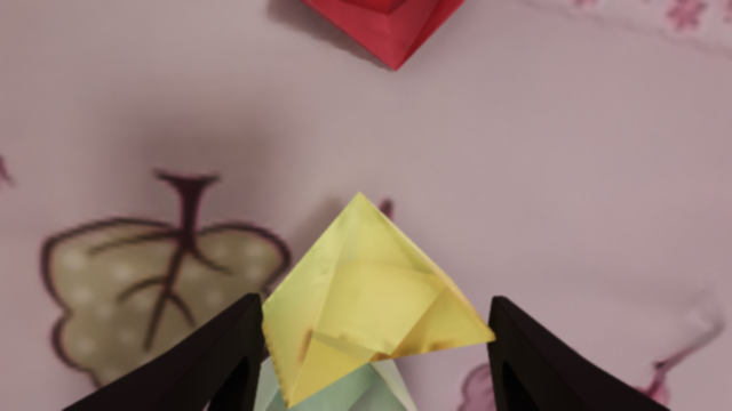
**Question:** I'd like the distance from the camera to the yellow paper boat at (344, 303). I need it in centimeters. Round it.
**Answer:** 11cm

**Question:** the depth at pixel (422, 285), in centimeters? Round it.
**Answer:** 12cm

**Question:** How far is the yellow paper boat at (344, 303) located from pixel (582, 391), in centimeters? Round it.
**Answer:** 6cm

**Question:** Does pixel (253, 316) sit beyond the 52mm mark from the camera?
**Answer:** yes

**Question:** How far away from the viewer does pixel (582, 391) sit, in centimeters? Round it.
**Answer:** 7cm

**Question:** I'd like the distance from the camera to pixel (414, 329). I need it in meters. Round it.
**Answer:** 0.13m

